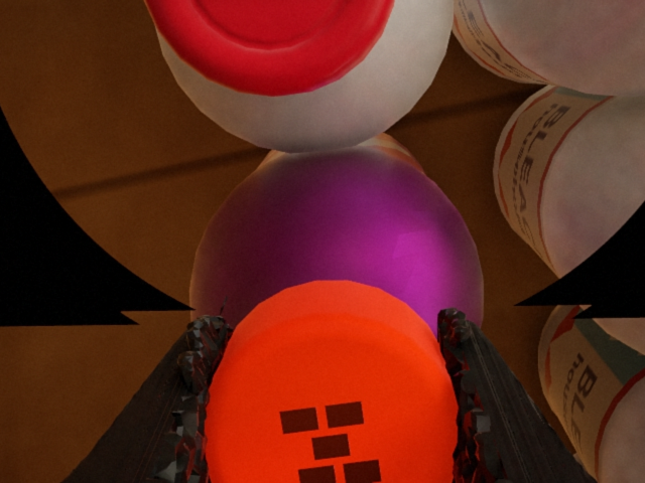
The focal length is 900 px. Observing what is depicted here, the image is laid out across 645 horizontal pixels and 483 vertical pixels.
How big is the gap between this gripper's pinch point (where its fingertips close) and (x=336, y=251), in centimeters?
1.7

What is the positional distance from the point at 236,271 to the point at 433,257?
3.0 centimetres

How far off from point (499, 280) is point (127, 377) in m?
0.12

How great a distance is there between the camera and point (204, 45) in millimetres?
98

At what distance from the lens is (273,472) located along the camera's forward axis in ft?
0.33

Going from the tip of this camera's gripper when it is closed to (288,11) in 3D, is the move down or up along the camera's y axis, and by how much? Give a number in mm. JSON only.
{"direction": "up", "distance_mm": 39}

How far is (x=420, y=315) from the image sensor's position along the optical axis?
0.13 meters

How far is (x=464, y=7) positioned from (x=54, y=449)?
0.617 feet

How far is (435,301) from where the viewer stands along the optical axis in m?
0.13

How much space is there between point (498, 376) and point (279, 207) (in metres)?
0.06

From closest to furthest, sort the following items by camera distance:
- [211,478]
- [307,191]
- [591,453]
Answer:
[211,478], [307,191], [591,453]

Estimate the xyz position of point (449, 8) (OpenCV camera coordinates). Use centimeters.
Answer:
(2.2, -4.0, 15.3)

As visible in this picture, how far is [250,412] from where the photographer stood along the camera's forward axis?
9.9 cm

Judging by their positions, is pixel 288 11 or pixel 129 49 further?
pixel 129 49

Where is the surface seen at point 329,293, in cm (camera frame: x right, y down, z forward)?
(0.1, 0.6, 10.6)

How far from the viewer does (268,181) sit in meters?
0.15

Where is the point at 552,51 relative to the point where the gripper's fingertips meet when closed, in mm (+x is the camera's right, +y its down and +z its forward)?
(38, -47, 37)

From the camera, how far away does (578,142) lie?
17.4 cm

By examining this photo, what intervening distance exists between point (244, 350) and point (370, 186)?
53mm

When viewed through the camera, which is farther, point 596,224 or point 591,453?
point 591,453

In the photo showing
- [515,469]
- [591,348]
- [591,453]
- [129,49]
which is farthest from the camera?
[129,49]

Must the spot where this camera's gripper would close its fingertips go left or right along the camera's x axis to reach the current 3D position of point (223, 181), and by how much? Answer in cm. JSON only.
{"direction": "left", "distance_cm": 3.1}

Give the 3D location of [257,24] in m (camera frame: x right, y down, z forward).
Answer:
(-0.007, -0.024, 0.098)

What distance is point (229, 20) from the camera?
9.8 cm

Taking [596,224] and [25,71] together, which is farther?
[25,71]

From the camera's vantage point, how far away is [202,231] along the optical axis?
0.28m

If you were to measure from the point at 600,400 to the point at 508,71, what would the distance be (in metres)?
0.08
